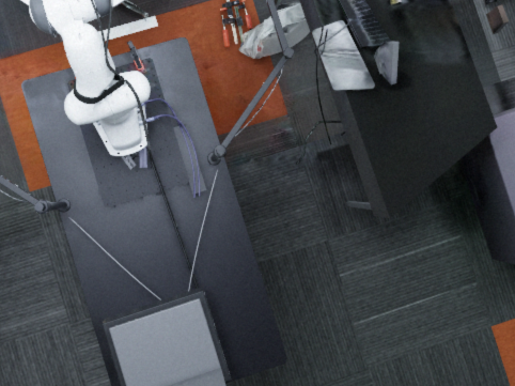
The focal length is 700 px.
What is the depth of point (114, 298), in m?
2.404
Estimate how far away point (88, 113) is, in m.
2.022
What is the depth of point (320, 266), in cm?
320.5
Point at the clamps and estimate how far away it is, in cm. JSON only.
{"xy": [229, 3], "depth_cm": 322.4}
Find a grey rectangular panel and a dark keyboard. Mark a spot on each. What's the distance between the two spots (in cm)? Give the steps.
Grey rectangular panel: at (175, 350), depth ≈ 229.9 cm
Dark keyboard: at (361, 30), depth ≈ 249.8 cm
Gap in the image plane ≈ 125.4 cm
Depth gap = 249.8 - 229.9 = 19.9 cm
Distance = √(gap in the image plane² + depth gap²) = √(125.4² + 19.9²) = 127.0 cm
